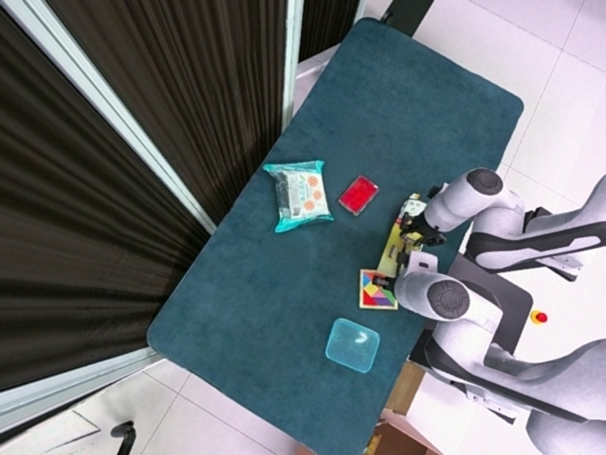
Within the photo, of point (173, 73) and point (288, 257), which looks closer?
point (173, 73)

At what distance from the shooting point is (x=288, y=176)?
107.3 centimetres

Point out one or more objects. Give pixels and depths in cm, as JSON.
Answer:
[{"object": "wooden tangram puzzle", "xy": [360, 281], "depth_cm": 104.5}, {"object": "red box", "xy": [364, 195], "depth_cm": 110.0}]

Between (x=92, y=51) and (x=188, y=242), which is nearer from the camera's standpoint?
(x=92, y=51)

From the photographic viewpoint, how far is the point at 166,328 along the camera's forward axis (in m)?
0.979

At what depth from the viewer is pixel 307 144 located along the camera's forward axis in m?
1.144

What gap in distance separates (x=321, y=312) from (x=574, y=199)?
1914 mm

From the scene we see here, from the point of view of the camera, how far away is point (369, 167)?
1.143 meters

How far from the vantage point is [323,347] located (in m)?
1.000

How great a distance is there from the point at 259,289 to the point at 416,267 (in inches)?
19.40

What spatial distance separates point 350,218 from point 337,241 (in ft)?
0.296

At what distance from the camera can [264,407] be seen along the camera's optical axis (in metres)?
0.952

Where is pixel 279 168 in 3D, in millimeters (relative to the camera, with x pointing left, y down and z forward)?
(77, -194, 1101)

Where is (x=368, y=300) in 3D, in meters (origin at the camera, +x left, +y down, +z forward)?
(-0.202, 0.226, 1.033)

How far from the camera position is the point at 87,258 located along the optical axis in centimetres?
61.9

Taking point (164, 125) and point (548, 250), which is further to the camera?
point (164, 125)

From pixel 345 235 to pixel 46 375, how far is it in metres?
0.804

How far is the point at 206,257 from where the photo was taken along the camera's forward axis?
1.033 metres
